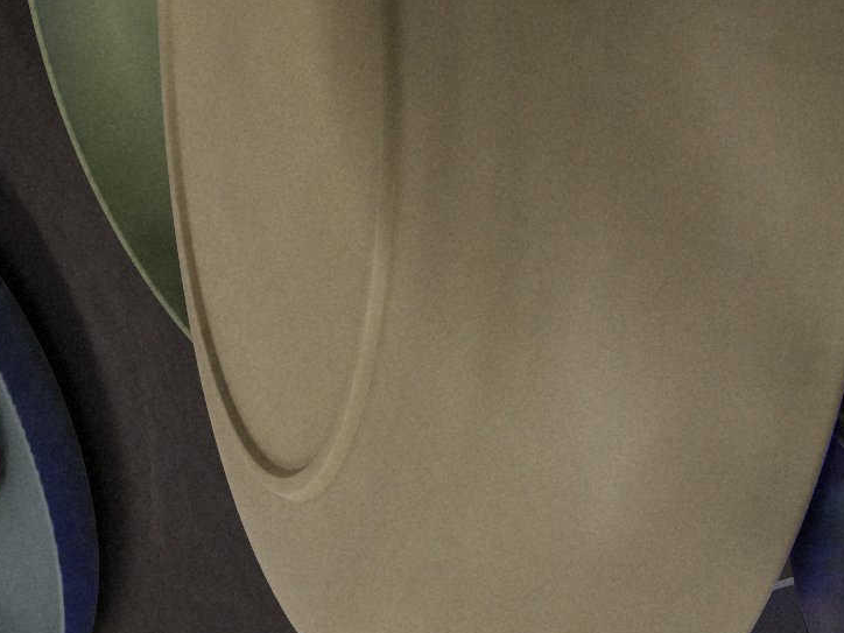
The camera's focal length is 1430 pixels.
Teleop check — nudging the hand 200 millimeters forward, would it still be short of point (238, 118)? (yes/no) No.
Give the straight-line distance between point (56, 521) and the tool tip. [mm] 272 millimeters.
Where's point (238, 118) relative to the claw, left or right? Left.
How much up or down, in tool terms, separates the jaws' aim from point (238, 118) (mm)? Up 2 millimeters.
